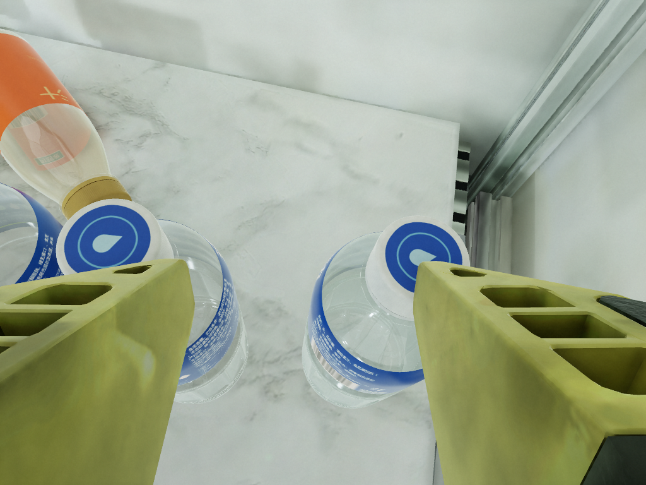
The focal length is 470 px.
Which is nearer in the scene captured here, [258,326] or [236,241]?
[258,326]

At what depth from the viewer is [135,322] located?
0.07 m

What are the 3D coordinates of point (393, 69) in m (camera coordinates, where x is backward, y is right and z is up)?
(-0.354, 0.053, 0.130)

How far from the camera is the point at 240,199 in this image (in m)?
0.34

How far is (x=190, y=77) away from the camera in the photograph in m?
0.39

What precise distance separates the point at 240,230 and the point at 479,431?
0.28 meters

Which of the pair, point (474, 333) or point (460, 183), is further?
point (460, 183)

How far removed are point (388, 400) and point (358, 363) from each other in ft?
0.44

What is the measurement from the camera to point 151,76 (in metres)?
0.38

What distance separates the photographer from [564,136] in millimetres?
340

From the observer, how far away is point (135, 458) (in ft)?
0.24

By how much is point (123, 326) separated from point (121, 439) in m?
0.02

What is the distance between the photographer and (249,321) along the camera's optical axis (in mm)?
308

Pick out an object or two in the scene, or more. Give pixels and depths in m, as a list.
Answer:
- plastic bottle (31, 115): 0.290 m

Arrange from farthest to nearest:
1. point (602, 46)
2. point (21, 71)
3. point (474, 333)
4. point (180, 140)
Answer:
1. point (180, 140)
2. point (21, 71)
3. point (602, 46)
4. point (474, 333)

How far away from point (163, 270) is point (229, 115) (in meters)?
0.31

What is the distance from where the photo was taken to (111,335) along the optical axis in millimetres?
65

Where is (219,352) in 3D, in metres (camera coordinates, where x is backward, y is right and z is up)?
(-0.201, -0.044, -0.046)
